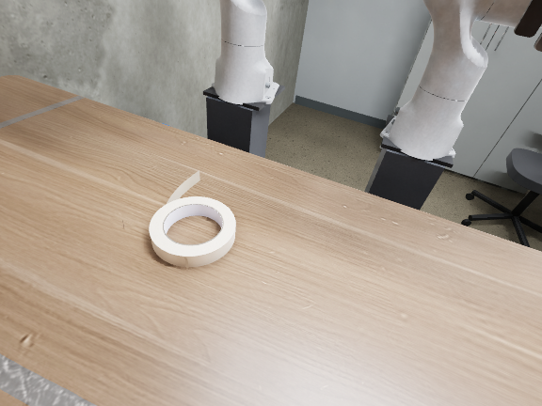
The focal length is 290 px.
Of the cream masking tape @ 197,254 and the point at 93,171, which is a longer way from the camera?
A) the cream masking tape @ 197,254
B) the point at 93,171

B

What's the straight distance from the cream masking tape @ 197,254 over to the point at 396,141?
A) 0.92 m
B) 0.21 m
C) 0.34 m
D) 0.56 m

D

The point at 396,141 is how far from the camera?
A) 0.36 m
B) 1.36 m
C) 0.70 m

C

